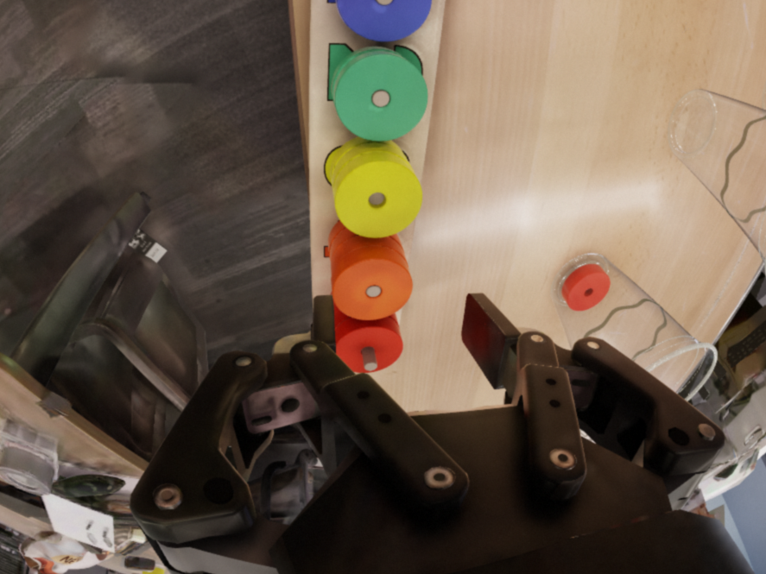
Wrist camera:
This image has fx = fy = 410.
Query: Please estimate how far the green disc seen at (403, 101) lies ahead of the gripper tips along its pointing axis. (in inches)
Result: 0.7 inches
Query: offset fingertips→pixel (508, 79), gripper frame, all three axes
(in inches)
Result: 2.5 inches right, then 3.9 inches up, then 1.9 inches forward
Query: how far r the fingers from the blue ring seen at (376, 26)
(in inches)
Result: 4.6 inches
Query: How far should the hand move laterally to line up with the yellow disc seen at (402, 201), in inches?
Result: 0.2 inches right
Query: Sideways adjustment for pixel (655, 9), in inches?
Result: 5.8 inches right
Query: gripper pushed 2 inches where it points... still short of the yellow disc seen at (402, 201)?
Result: no
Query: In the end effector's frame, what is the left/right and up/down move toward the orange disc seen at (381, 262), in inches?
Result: 0.2 inches left, then 0.6 inches up
